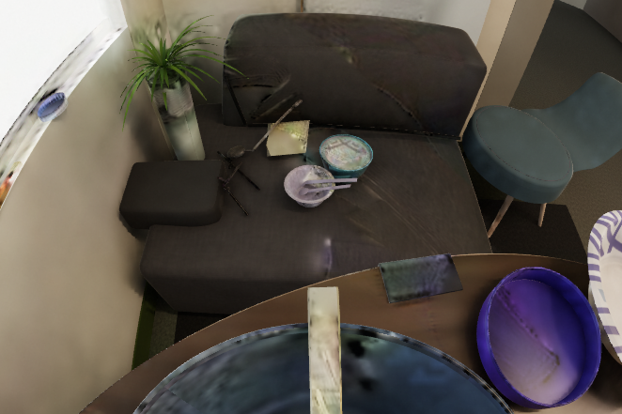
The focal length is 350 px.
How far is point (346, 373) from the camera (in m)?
0.15
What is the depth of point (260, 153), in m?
1.19
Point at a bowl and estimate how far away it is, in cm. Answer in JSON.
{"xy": [354, 148], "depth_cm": 111.2}
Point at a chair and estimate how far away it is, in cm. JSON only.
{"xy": [595, 114], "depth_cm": 128.5}
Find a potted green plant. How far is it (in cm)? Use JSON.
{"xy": [179, 125], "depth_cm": 96.9}
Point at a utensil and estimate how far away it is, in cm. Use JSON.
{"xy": [321, 403], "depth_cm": 12.1}
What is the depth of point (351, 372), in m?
0.15
